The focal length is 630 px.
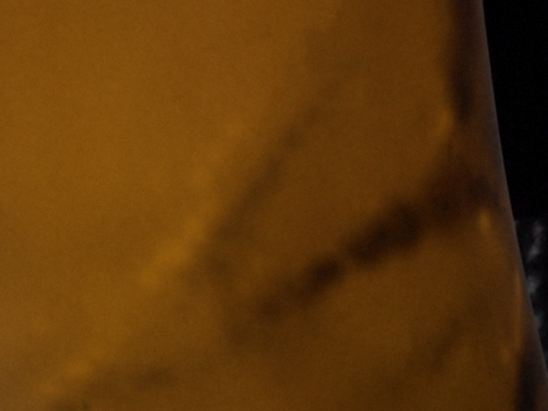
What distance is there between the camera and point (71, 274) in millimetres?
153

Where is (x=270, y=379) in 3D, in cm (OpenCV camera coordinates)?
(-0.1, 4.0, 14.5)

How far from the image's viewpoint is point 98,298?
15.2 centimetres

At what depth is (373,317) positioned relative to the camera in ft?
0.475

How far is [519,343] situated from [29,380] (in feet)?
0.431

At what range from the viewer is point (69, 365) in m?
0.159

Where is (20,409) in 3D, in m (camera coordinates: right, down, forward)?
(-0.071, 0.057, 0.175)

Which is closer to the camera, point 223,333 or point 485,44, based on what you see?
point 223,333

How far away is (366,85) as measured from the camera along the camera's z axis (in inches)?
5.46

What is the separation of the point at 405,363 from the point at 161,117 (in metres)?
0.080

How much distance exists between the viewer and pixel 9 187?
0.156 meters

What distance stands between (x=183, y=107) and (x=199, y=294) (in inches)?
1.67

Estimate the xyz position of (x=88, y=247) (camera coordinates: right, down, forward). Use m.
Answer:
(-0.044, 0.010, 0.150)

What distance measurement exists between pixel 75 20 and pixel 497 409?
0.444 feet

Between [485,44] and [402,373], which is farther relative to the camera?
[485,44]

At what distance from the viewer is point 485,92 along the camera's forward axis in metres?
0.164

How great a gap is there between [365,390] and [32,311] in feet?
0.283

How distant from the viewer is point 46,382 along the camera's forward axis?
16.5 centimetres

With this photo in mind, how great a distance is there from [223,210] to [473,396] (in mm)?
75

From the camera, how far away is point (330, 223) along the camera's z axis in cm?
14.2
